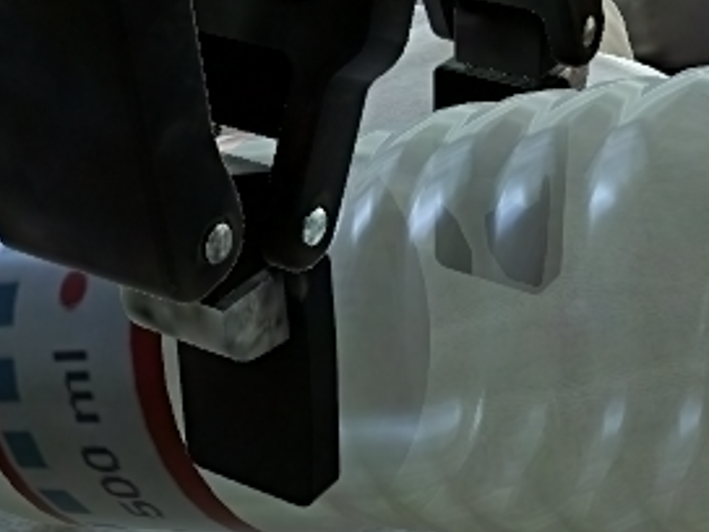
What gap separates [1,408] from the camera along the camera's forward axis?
251mm

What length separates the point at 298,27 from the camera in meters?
0.184

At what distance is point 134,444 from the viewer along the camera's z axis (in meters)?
0.236

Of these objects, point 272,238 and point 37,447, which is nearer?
point 272,238

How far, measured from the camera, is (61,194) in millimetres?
171

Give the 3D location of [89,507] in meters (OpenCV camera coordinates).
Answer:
(-0.042, 0.038, 0.256)

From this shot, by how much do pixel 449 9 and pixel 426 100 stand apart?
0.261 m

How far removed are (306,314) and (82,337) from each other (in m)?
0.052

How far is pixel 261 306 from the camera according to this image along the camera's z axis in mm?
195

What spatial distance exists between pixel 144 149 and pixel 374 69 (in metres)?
0.038

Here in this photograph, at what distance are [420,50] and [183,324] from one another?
0.408 metres

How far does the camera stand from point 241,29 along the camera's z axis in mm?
188

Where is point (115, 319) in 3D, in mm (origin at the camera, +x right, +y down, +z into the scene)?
(-35, 8, 233)

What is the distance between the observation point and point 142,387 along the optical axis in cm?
23.0

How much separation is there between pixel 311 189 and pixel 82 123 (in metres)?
0.034

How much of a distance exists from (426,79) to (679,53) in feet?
5.272

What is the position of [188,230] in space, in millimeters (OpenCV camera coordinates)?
(-18, -4, 169)

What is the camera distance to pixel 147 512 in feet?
0.816

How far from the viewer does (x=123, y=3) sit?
0.151 meters
